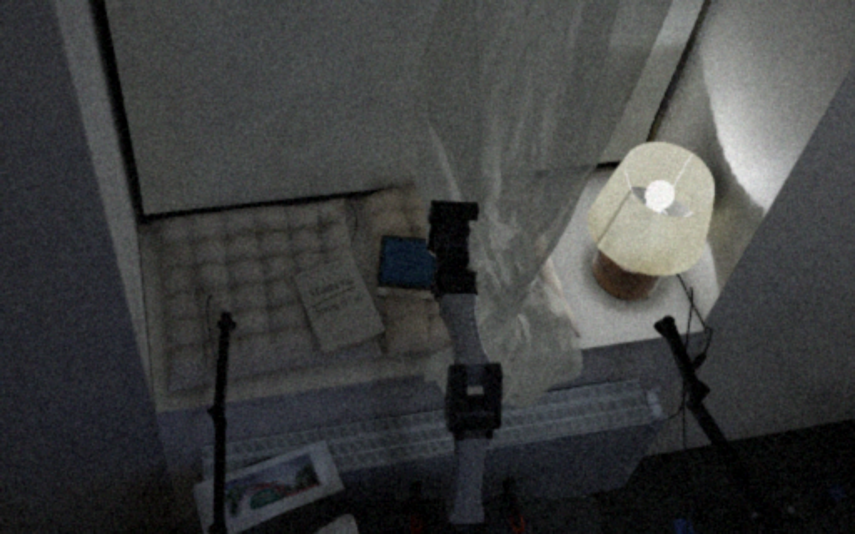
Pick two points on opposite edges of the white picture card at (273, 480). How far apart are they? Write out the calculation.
Actual size: about 12.2 cm
Opposite edges: (265, 459), (286, 510)
Size in the image = sqrt((286 - 265)^2 + (510 - 459)^2) = 55 px
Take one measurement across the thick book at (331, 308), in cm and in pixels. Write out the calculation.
Actual size: about 13.7 cm
Opposite edges: (309, 318), (368, 294)
Size in the image = sqrt((368 - 309)^2 + (318 - 294)^2) = 64 px
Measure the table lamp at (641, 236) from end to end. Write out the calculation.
Actual size: about 37.7 cm
Opposite edges: (606, 290), (696, 155)
Size in the image = sqrt((696 - 606)^2 + (290 - 155)^2) = 162 px
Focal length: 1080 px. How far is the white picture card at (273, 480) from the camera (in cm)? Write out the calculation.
Distance = focal length * actual size / size in the image = 1080 * 12.2 / 55 = 239.6 cm
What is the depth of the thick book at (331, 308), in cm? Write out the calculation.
Distance = focal length * actual size / size in the image = 1080 * 13.7 / 64 = 231.2 cm
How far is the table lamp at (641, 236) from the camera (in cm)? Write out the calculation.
Distance = focal length * actual size / size in the image = 1080 * 37.7 / 162 = 251.3 cm
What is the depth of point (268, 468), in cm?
237.7
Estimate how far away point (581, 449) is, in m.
2.605
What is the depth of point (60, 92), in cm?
146.1
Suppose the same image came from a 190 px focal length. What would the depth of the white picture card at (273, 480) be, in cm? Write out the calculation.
Distance = focal length * actual size / size in the image = 190 * 12.2 / 55 = 42.1 cm
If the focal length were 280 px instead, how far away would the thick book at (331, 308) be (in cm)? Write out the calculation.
Distance = focal length * actual size / size in the image = 280 * 13.7 / 64 = 59.9 cm
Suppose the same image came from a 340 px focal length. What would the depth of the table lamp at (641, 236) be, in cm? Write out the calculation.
Distance = focal length * actual size / size in the image = 340 * 37.7 / 162 = 79.1 cm
